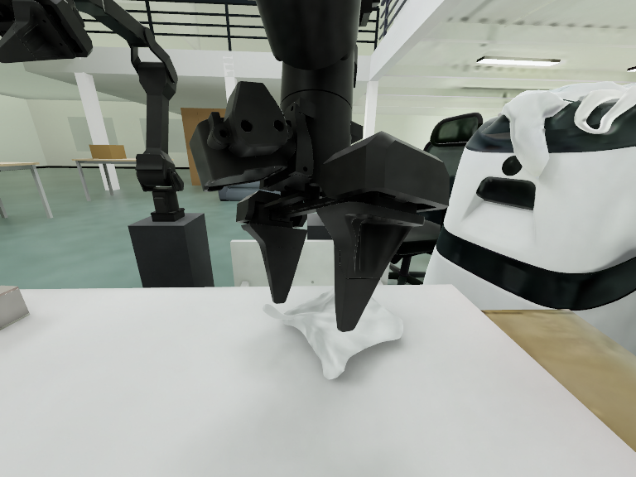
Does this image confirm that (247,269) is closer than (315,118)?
No

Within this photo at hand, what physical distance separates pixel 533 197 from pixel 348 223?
2.621ft

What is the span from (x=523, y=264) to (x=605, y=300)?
0.17 metres

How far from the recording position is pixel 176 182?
0.67m

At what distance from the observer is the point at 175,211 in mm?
689

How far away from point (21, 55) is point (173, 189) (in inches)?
14.75

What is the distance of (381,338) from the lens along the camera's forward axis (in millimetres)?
247

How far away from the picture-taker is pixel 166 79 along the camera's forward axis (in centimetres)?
63.6

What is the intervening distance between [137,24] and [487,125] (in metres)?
0.99

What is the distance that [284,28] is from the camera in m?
0.13

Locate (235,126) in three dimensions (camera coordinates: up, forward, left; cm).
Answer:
(5.4, 12.0, 3.9)

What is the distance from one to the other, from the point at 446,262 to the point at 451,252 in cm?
4.2

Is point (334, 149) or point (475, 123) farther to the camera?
point (475, 123)

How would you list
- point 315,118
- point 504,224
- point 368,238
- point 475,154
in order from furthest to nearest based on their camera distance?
1. point 475,154
2. point 504,224
3. point 315,118
4. point 368,238

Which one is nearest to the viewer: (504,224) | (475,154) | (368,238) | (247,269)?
(368,238)

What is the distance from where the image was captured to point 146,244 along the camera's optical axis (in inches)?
26.10

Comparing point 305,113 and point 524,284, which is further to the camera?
point 524,284

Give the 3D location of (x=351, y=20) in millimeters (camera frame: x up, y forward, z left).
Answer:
(115, 133, -18)

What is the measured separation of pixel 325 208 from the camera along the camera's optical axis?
0.417 feet

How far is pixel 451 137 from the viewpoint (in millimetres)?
1610

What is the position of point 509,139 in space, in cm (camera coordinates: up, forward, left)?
(29.6, 75.1, -57.3)

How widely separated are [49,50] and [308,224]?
20.37 inches

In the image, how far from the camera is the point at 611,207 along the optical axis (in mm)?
552
